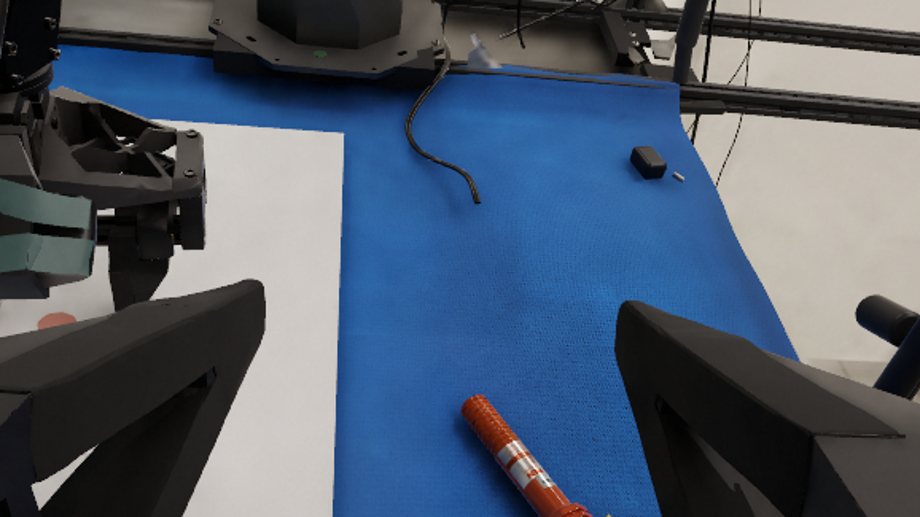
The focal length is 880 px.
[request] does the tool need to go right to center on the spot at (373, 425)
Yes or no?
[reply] no
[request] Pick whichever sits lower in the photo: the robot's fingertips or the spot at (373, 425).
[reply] the spot at (373, 425)
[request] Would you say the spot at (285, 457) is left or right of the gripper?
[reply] left
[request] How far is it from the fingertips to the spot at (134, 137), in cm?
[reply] 27.8 centimetres
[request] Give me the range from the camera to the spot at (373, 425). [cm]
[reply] 49.7 centimetres
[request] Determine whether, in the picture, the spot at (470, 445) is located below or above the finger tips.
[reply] below
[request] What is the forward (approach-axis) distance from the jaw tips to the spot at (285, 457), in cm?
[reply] 19.6 centimetres
